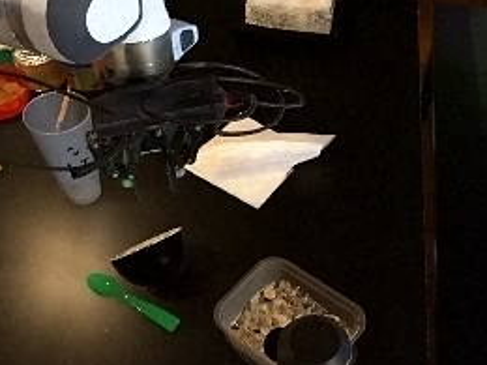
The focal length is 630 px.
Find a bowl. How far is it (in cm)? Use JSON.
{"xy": [148, 268], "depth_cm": 87.6}
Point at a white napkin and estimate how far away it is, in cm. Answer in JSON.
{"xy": [261, 154], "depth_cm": 111.6}
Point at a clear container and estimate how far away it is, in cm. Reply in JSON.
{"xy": [321, 296], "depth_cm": 88.9}
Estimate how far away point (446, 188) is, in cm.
152.4
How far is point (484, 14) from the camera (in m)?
1.998
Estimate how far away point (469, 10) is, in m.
2.006
